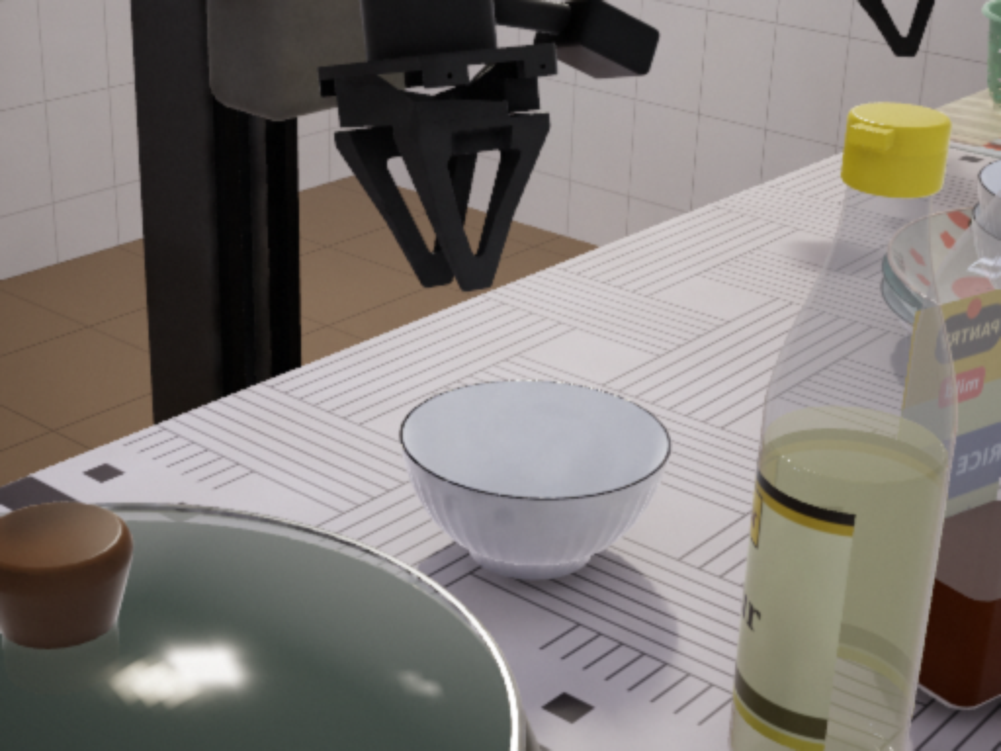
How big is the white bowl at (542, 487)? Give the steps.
Physical size ≈ 10.5 cm
Opposite edges: (409, 479), (662, 479)
Size in the image = 662 − 409 = 253 px
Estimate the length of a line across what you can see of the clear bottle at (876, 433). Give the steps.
Physical size ≈ 6.1 cm
Opposite edges: (762, 420), (955, 443)
Size in the image = √((955 − 762)² + (443 − 420)²) = 194 px
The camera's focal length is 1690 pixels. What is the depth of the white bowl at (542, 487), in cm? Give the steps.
Distance from the camera = focal length × physical size / size in the image = 1690 × 10.5 / 253 = 70.1 cm
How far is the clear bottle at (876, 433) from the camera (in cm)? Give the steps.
Distance from the camera = focal length × physical size / size in the image = 1690 × 6.1 / 194 = 53.1 cm
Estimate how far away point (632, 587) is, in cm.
72.4
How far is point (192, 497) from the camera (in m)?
0.780
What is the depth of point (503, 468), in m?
0.772
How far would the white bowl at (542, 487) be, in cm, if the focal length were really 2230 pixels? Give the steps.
Distance from the camera = focal length × physical size / size in the image = 2230 × 10.5 / 253 = 92.5 cm
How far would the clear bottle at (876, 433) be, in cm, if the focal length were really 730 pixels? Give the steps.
Distance from the camera = focal length × physical size / size in the image = 730 × 6.1 / 194 = 23.0 cm
